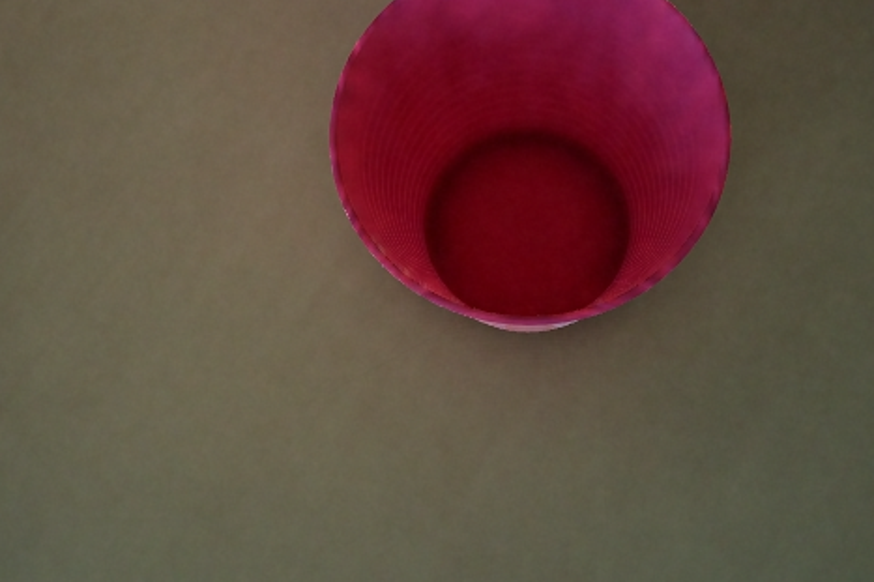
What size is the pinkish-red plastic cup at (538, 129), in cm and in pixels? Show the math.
Real size ≈ 7.6 cm
Edge pixels: (393, 275), (667, 0)
Size in pixels = √((667 - 393)² + (275 - 0)²) = 388 px
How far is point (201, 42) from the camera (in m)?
0.325
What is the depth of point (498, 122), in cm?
29.1
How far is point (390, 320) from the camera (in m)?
0.291
